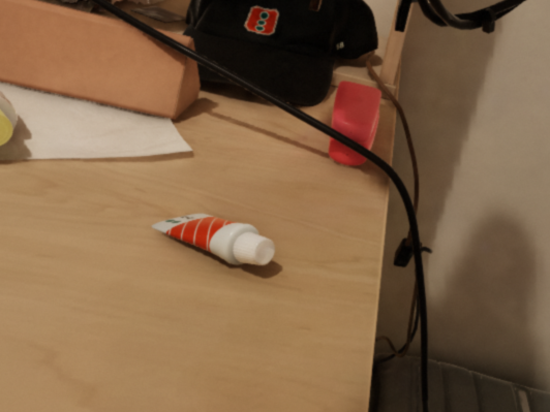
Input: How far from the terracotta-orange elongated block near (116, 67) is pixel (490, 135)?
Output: 61.1 cm
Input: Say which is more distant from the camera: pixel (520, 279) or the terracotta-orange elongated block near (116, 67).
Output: I'd go with pixel (520, 279).
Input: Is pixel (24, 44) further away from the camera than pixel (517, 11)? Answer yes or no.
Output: no
